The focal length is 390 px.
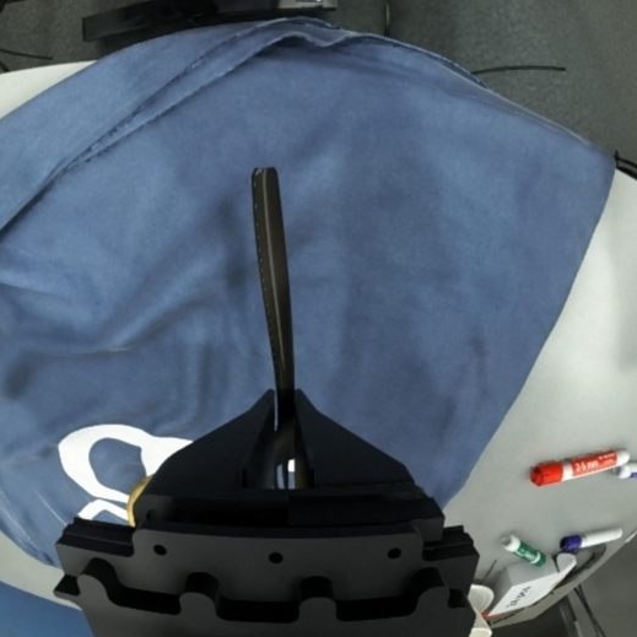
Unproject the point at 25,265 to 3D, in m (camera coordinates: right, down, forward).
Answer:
(-0.171, -0.033, 0.185)

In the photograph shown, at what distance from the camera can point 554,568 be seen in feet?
1.256

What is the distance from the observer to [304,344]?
223mm

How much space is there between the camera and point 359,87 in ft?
0.526

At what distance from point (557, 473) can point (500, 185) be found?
0.254 m

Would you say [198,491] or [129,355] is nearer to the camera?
[198,491]

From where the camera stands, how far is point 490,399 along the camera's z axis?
252mm

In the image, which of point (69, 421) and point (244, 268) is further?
point (69, 421)

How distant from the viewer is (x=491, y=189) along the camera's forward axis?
18.8 cm

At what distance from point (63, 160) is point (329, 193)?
0.450 feet

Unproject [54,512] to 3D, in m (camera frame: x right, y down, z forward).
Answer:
(-0.262, 0.193, 0.298)

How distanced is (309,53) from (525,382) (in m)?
0.243

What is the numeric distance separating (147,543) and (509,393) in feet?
0.841

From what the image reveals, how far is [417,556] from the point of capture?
0.058 m

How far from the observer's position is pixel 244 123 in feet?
0.546

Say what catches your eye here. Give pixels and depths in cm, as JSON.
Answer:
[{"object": "white box", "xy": [514, 593], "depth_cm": 38.8}, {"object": "blue marker", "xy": [633, 469], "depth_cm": 30.5}, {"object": "red marker", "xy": [609, 462], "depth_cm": 28.8}, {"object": "black plastic fork", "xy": [280, 322], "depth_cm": 12.7}]

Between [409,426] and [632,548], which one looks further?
[632,548]

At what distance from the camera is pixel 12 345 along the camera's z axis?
20.4 cm
